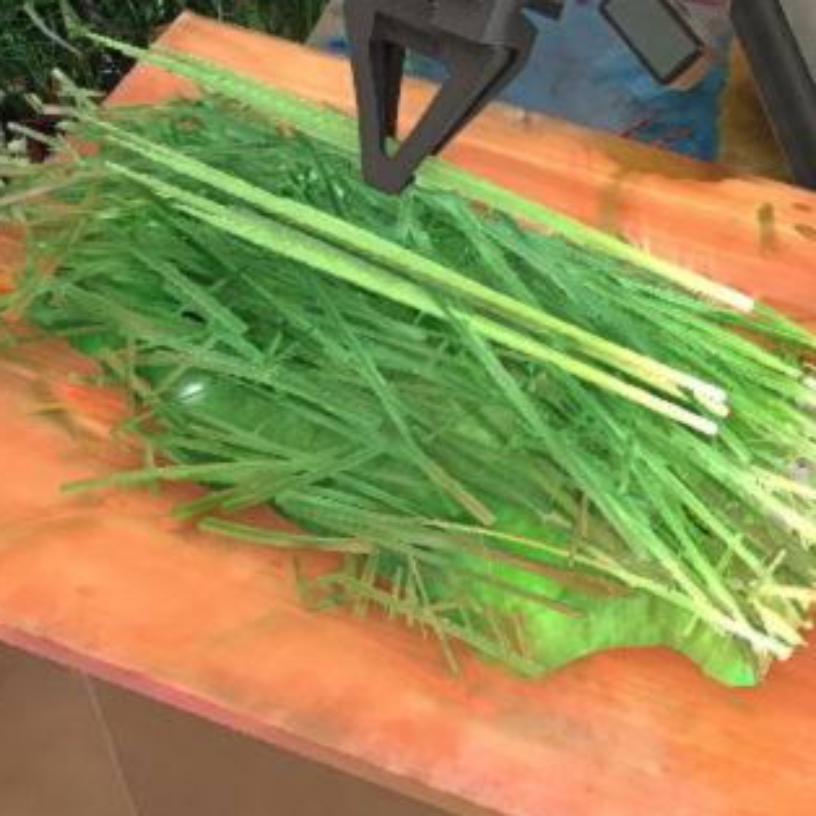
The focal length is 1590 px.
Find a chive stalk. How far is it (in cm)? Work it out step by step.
Position in the image: (547, 216)
Edge pixels: (421, 165), (753, 300)
Apparent span = √((753 − 421)² + (300 − 165)²) = 358 px
Real span ≈ 14.7 cm
Distance = focal length × real span ÷ apparent span = 1590 × 14.7 ÷ 358 = 65.3 cm
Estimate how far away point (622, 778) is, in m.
0.624
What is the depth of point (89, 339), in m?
0.744
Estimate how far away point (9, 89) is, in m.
0.884
